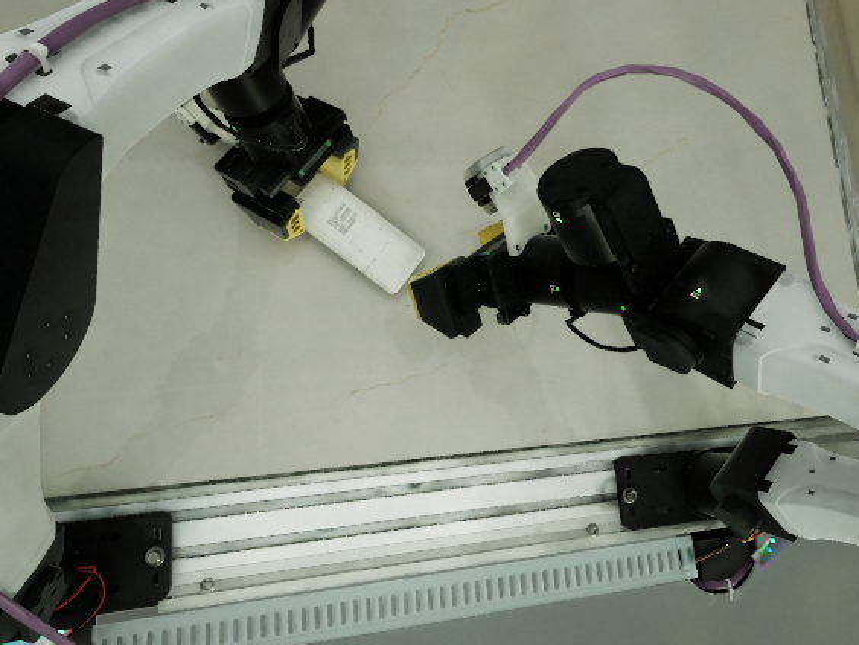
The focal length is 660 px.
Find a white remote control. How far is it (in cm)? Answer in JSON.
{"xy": [354, 235], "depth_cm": 63.0}
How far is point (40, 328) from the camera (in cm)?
26.2
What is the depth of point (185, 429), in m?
0.579
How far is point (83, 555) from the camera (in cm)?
53.4
